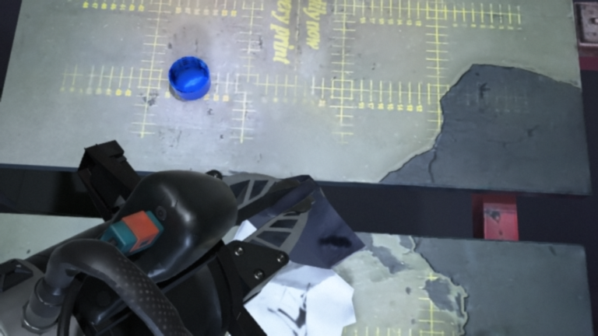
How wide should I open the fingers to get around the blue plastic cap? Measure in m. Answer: 0.040 meters
